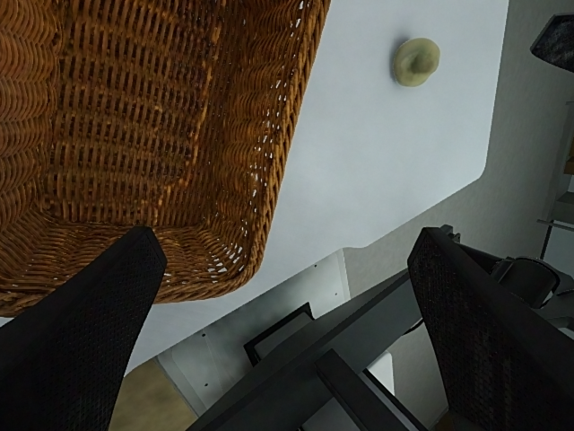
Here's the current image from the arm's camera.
[INFO] distance from camera to point (345, 42): 33.0 cm.
[INFO] distance from camera to the pale yellow lumpy food at (418, 63): 35.9 cm.
[INFO] distance from camera to point (290, 309): 67.7 cm.
[INFO] distance from camera to point (472, 272): 7.7 cm.
[INFO] distance from camera to point (343, 376): 40.8 cm.
[INFO] distance from camera to point (273, 244): 36.8 cm.
[INFO] point (537, 45) z distance from camera: 17.2 cm.
